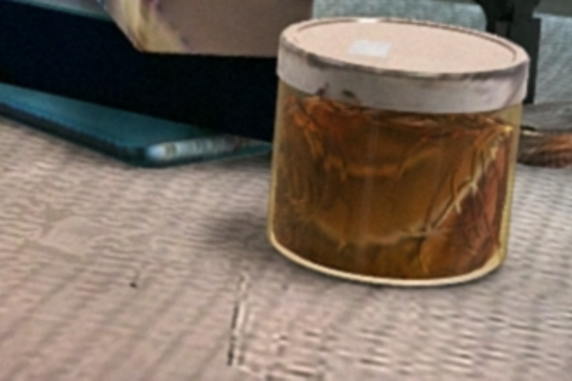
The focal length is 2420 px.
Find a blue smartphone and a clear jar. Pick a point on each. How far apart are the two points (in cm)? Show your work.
Blue smartphone: at (98, 136), depth: about 85.3 cm
Clear jar: at (442, 176), depth: about 73.3 cm
Difference across the image: about 11.9 cm
Depth difference = 85.3 - 73.3 = 12.0 cm
Total distance = sqrt(difference across the image^2 + depth difference^2) = sqrt(11.9^2 + 12.0^2) = 16.9 cm
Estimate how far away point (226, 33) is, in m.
0.84
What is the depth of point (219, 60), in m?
0.86
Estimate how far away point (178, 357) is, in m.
0.66
